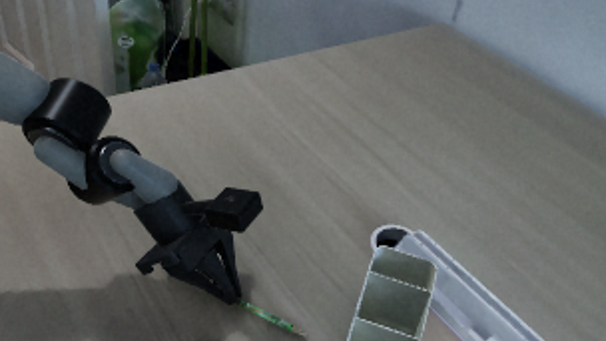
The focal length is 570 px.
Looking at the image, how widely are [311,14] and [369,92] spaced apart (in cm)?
82.2

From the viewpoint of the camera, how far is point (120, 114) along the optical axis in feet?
2.931

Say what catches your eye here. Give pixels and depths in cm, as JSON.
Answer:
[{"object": "white pen holder", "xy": [389, 272], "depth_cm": 59.1}]

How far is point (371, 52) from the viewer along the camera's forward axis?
1.159 m

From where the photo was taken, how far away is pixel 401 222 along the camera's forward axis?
776 millimetres

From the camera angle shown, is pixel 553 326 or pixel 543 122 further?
pixel 543 122

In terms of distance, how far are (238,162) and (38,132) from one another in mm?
343

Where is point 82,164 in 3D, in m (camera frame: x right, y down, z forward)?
(-0.205, -0.006, 0.539)

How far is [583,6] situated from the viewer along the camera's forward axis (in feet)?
3.446

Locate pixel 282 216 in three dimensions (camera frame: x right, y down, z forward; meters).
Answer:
(-0.027, 0.060, 0.760)

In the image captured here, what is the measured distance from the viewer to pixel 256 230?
0.735 metres

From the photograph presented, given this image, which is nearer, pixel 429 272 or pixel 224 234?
pixel 429 272

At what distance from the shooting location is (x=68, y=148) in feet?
1.753

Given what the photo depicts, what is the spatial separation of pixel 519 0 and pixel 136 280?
0.949 meters

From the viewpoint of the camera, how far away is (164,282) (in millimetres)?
658

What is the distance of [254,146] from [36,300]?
0.365 metres

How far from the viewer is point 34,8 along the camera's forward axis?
1.748 m
